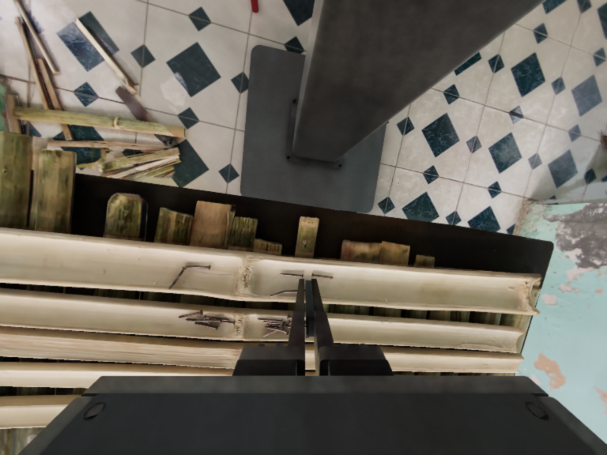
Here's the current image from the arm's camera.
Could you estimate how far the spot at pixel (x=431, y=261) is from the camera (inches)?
8.1 inches

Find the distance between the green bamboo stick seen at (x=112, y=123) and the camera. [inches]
23.1 inches

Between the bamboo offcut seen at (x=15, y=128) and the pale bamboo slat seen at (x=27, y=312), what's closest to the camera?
the pale bamboo slat

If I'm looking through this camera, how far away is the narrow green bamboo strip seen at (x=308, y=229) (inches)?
7.3 inches

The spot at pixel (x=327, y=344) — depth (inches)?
3.5 inches

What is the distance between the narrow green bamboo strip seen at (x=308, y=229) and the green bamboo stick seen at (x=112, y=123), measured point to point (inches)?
31.1 inches

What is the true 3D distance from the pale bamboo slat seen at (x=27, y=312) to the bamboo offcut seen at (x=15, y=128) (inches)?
33.3 inches

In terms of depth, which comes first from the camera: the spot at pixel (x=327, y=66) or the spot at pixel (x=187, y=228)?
the spot at pixel (x=187, y=228)

